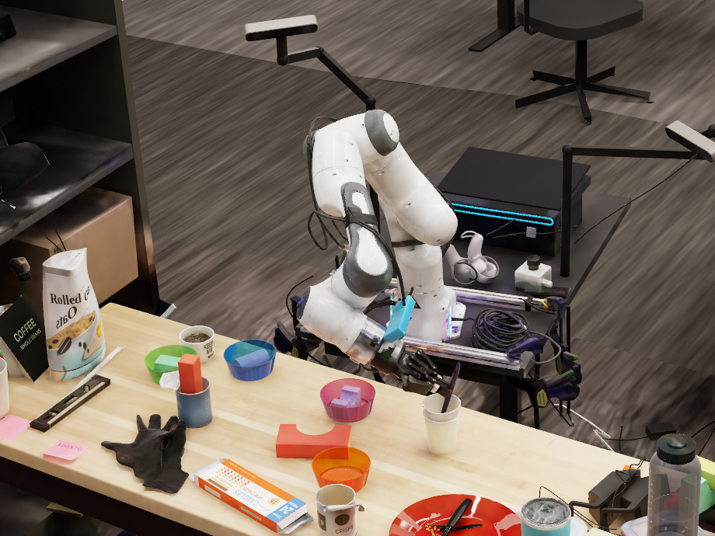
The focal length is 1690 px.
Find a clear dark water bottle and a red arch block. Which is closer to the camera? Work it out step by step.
Clear dark water bottle: pixel (681, 464), depth ~ 298.6 cm
Red arch block: pixel (285, 445), depth ~ 349.5 cm
Compare the depths: 298.6 < 349.5
Closer to the camera: clear dark water bottle
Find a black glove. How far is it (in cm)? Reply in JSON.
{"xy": [144, 456], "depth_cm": 349.8}
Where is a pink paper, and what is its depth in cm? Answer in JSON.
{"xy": [9, 422], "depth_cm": 368.2}
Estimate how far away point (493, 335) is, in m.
4.074
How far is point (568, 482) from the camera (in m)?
3.385
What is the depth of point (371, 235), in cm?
342.0
